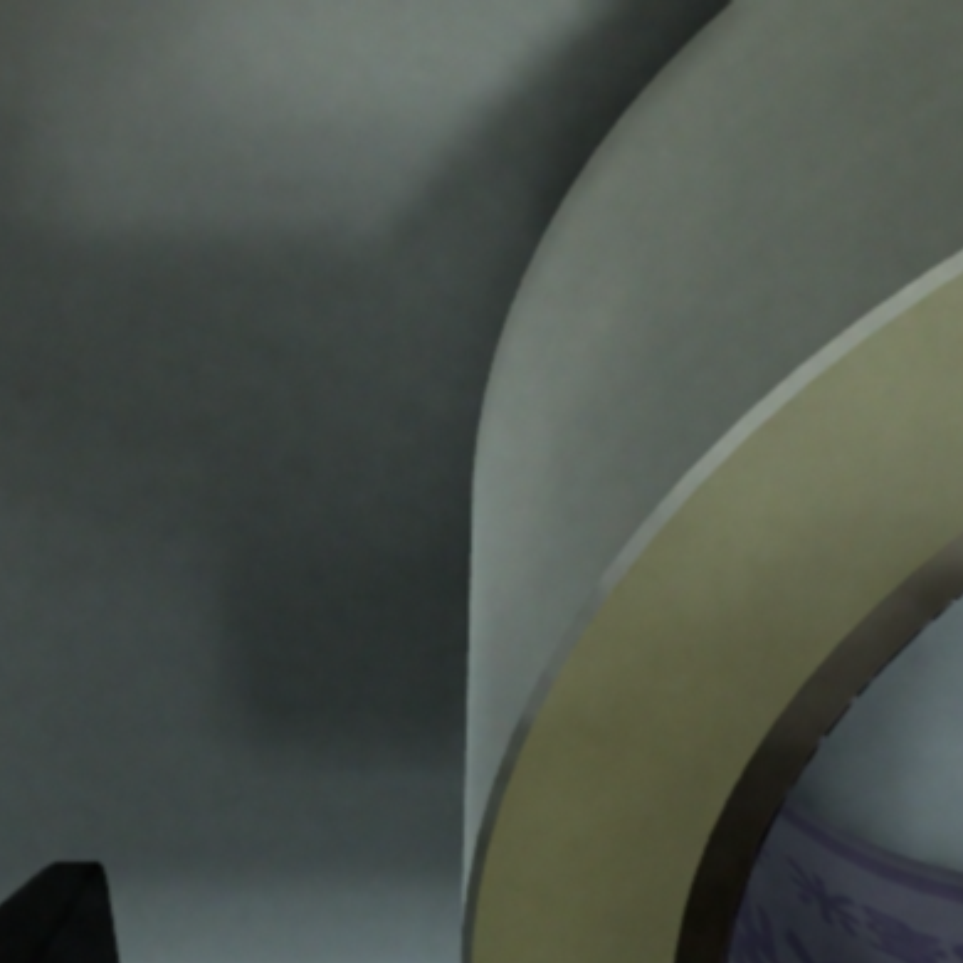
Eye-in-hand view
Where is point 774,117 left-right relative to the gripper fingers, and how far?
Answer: 0.010 meters right
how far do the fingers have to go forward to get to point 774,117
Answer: roughly 0.022 meters
